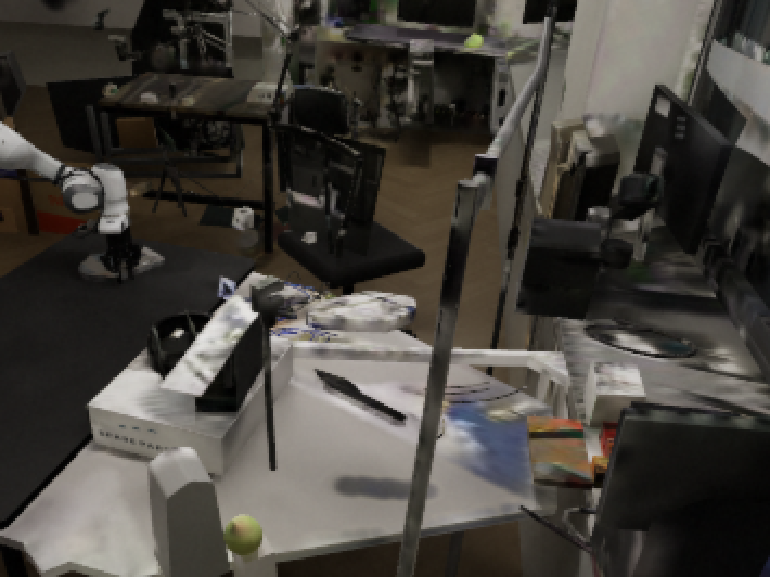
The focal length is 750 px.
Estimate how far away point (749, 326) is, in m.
1.99
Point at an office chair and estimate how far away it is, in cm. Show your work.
Position in the image: (315, 176)
Edge pixels: (293, 95), (363, 281)
Apparent span = √((363 - 293)² + (281 - 95)²) = 199 px
True span ≈ 76.1 cm
Distance = focal length × true span / apparent span = 750 × 76.1 / 199 = 286.8 cm
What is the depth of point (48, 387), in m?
1.83
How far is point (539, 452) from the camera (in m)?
1.61
